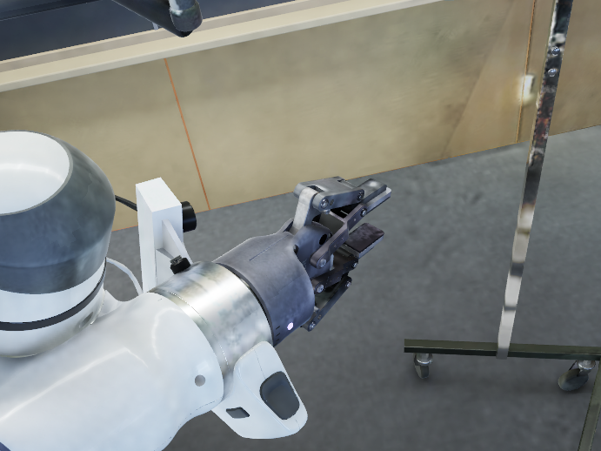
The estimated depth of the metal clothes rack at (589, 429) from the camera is 65.4 in.
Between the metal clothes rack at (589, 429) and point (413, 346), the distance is 17.0 in.
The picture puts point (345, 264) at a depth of 23.8 in.
